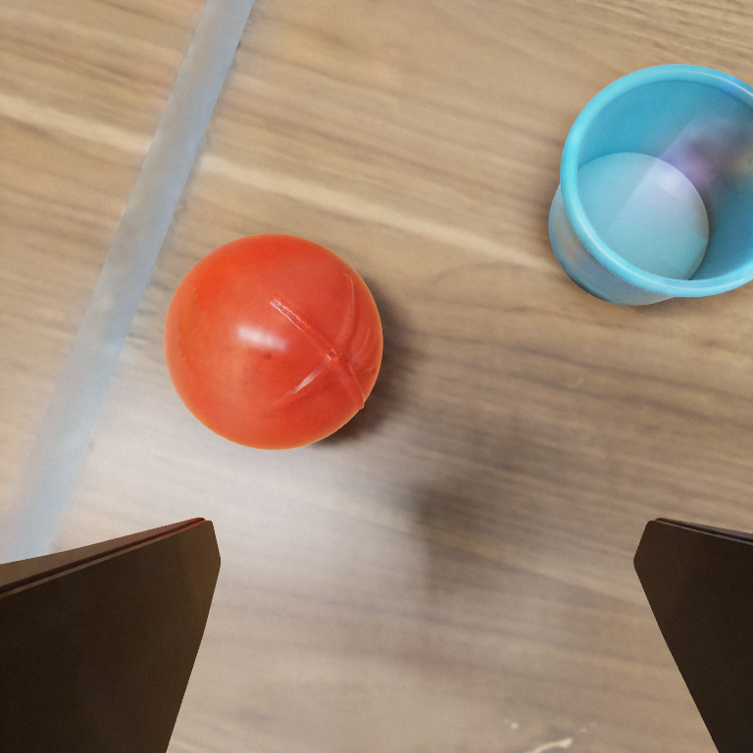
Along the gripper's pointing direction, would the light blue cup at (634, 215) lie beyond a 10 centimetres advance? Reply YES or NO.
YES
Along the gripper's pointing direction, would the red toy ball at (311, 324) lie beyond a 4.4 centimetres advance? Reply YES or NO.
YES
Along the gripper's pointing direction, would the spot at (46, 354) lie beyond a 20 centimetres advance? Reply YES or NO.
NO
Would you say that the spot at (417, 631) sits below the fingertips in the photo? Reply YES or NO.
YES
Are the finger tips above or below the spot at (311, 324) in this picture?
below
